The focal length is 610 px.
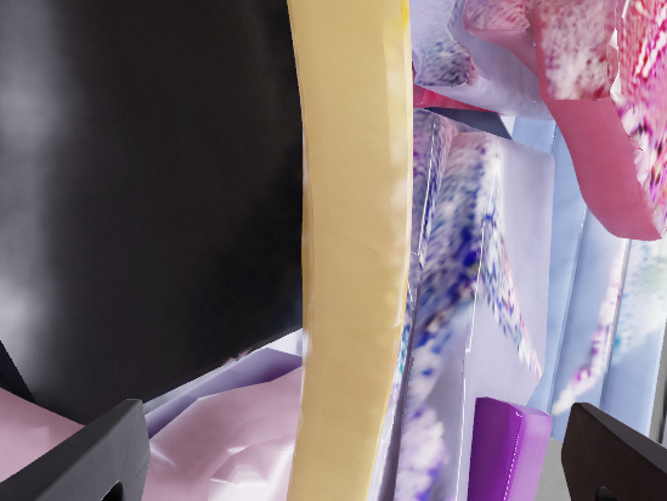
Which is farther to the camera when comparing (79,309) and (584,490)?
(79,309)

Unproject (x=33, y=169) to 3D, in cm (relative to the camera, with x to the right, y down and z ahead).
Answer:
(-10.2, -2.7, 20.7)

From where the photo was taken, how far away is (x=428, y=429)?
0.419 metres

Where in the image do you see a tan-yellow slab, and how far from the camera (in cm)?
(348, 142), 11.1 cm

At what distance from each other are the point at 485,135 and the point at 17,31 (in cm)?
36.8

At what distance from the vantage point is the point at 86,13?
8.98 inches

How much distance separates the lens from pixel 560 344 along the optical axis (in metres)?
0.796

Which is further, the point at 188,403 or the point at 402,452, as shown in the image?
the point at 402,452

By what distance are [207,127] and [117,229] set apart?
0.241 feet

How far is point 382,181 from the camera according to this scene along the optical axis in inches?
4.51

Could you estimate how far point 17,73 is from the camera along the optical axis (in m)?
0.204

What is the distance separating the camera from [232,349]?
0.293 meters

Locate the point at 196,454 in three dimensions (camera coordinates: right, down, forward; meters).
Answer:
(-0.063, 0.093, 0.278)

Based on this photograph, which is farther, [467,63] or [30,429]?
[467,63]

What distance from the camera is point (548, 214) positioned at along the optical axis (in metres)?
0.739

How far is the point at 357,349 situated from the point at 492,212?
36.8cm

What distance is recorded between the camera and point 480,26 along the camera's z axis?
0.461 metres

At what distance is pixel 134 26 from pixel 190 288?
0.111m
